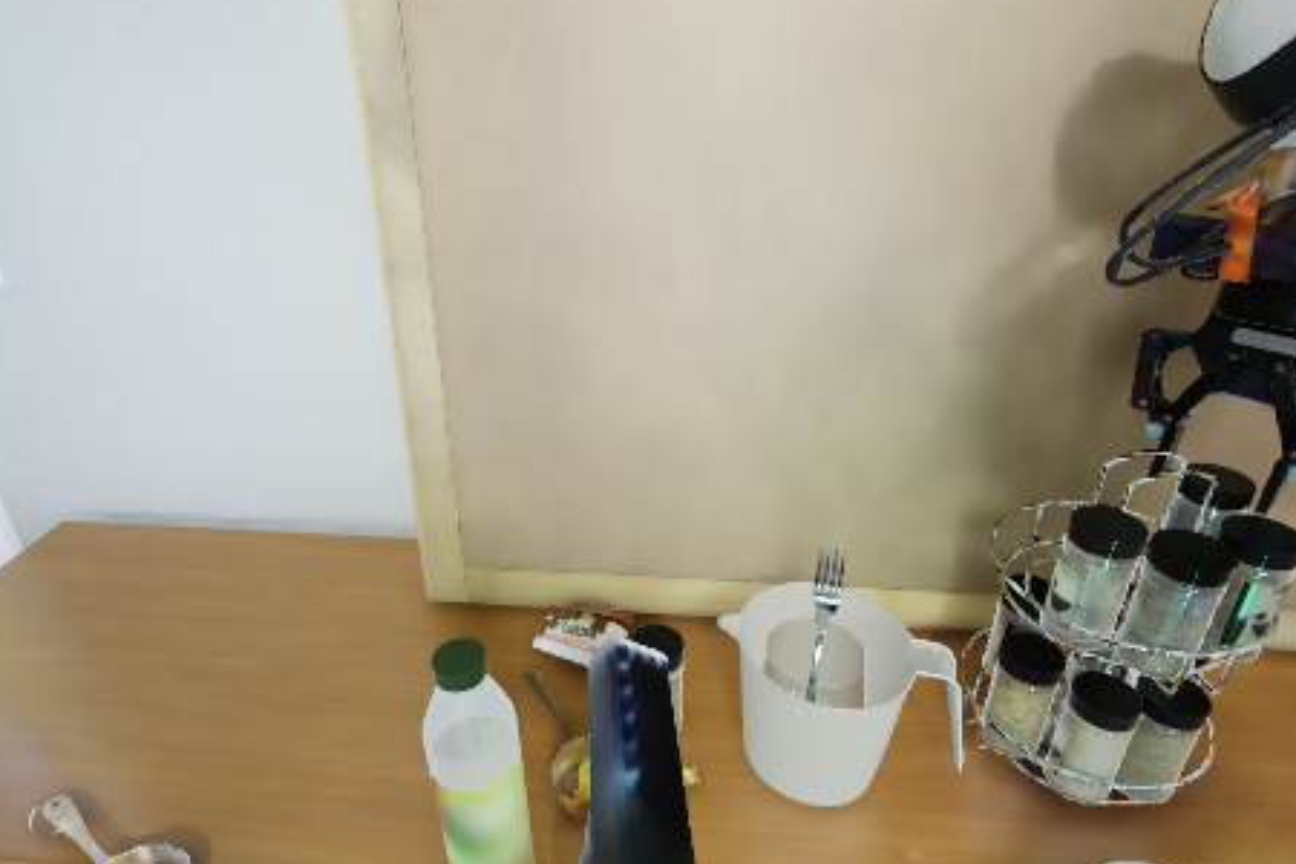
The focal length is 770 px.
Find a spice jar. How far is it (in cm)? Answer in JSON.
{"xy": [1092, 603], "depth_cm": 50.3}
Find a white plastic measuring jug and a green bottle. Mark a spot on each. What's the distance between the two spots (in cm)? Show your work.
White plastic measuring jug: at (779, 741), depth ≈ 55.6 cm
Green bottle: at (482, 856), depth ≈ 47.9 cm
Offset in the image plane ≈ 20.4 cm
Depth offset = 55.6 - 47.9 = 7.7 cm
Straight-line distance = sqrt(offset in the image plane^2 + depth offset^2) = sqrt(20.4^2 + 7.7^2) = 21.8 cm
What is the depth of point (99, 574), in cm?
85.4
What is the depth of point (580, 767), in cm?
60.9
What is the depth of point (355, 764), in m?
0.62
